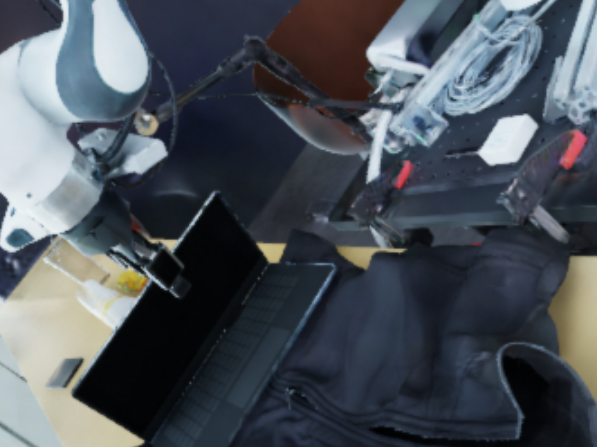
Less than 30 cm between the lens and the black garment at (358, 440)? True or false? -> False
whether the grey cable coil at (531, 42) is farther from the viewer than point (217, 352)
True or false? -> False
Figure out whether point (130, 20) or point (233, 237) is nearer the camera. -> point (130, 20)
What's the distance to point (410, 287) from the camera position? Answer in centimetres. A rough figure will do. Leave out the unit. -> 69
Estimate depth: point (489, 145). Answer in centimetres. A rough figure will do. Leave out the unit. -> 78
Which one's further back, point (386, 222) or point (383, 35)? -> point (383, 35)
